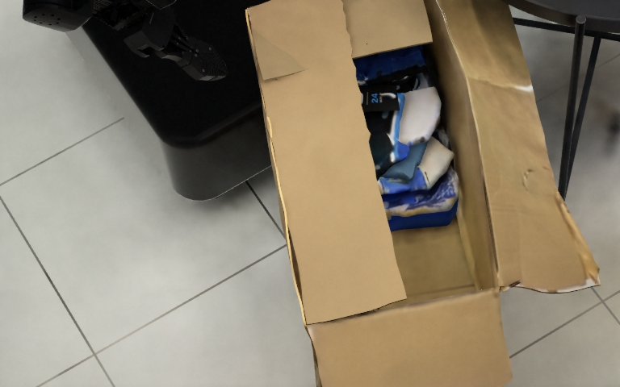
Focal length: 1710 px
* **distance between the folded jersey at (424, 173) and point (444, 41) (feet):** 0.8
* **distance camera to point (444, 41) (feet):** 9.8
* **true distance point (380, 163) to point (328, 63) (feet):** 0.7
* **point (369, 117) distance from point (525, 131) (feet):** 0.9
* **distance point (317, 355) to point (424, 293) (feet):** 1.3
